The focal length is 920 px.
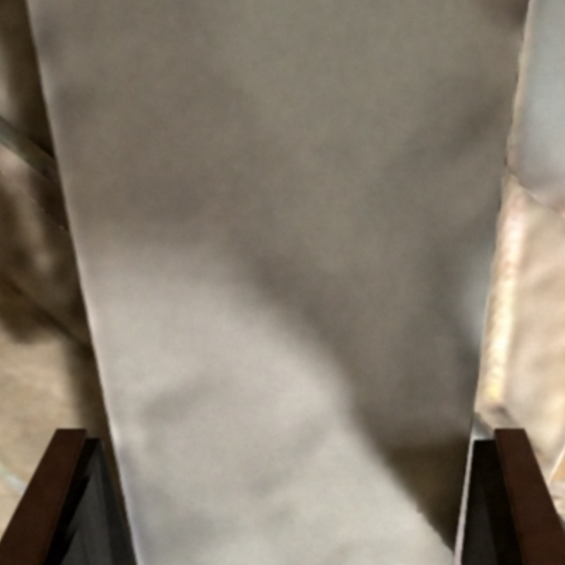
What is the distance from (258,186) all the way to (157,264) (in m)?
0.016

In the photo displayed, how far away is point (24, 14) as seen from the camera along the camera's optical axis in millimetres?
123

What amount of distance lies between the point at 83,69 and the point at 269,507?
68 millimetres

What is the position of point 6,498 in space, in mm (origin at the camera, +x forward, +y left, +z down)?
(173, 51, 40)

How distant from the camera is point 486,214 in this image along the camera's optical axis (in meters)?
0.107

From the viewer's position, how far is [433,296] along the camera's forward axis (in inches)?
4.47

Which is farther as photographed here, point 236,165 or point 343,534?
point 343,534

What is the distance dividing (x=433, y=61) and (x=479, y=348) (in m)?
0.039

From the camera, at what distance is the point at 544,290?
14.6 cm

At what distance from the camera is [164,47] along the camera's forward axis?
0.098 metres

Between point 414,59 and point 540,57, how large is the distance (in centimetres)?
3.0

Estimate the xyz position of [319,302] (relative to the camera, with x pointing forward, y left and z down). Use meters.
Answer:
(0.114, -0.005, 0.002)

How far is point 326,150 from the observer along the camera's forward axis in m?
0.104

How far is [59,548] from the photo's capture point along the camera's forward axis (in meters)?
0.112

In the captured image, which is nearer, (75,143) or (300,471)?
(75,143)

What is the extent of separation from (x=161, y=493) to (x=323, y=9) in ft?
0.238

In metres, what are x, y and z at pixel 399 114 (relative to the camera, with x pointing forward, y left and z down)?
(0.101, -0.013, -0.019)

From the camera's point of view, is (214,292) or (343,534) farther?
(343,534)

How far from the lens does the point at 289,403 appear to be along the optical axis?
12.3 centimetres

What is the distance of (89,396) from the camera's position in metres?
0.160
